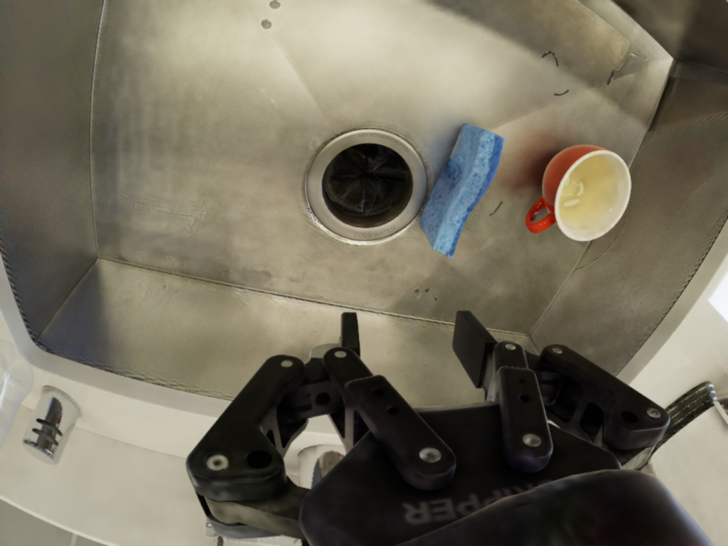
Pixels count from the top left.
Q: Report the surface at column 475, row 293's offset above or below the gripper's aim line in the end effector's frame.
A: The TCP, moving up or down in the gripper's frame to center on the surface at column 475, row 293, needs to go 0.068 metres down.
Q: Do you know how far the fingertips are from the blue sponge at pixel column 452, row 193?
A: Estimated at 0.155 metres.
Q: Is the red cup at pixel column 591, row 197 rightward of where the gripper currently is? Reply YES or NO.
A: YES
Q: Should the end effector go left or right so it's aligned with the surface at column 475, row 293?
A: From what I can see, right.
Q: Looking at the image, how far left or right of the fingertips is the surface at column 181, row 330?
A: Should be 0.179 metres to the left.
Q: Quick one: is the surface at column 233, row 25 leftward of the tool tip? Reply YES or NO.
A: YES
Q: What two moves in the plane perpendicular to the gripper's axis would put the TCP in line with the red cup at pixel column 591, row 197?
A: Go 0.208 metres to the right and 0.060 metres up.
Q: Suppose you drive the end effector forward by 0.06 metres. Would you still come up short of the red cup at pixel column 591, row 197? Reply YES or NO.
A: YES
